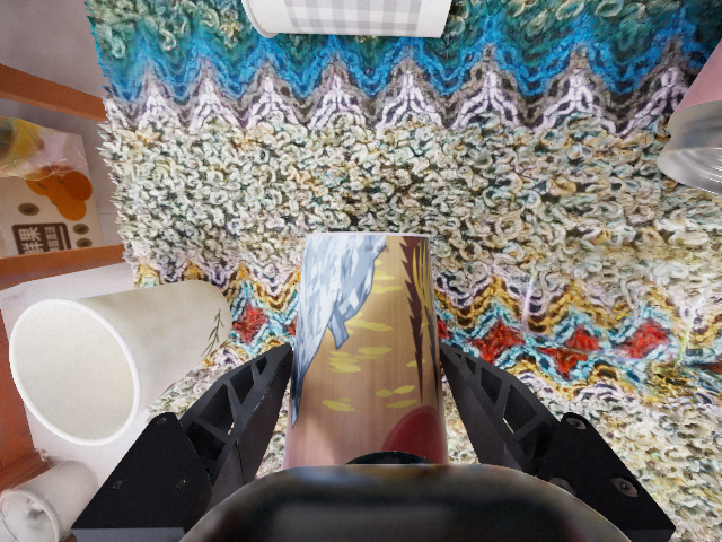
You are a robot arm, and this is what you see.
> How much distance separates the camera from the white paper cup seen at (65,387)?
0.171m
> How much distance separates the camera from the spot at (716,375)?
0.167m
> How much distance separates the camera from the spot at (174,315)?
0.174m
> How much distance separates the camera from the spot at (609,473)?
0.080m
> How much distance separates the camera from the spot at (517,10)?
0.160m
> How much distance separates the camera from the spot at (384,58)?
0.177m
